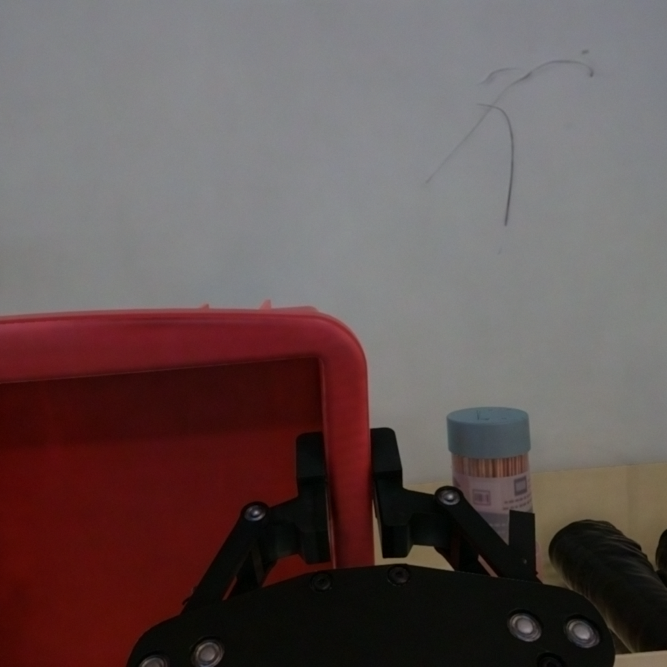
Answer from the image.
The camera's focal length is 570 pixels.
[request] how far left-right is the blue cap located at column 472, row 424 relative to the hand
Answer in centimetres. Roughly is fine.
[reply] Right 8cm.
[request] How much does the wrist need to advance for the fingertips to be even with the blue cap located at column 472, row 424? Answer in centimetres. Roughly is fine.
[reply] 13cm.
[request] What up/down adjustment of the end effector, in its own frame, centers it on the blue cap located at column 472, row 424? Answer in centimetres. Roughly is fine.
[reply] Down 10cm.
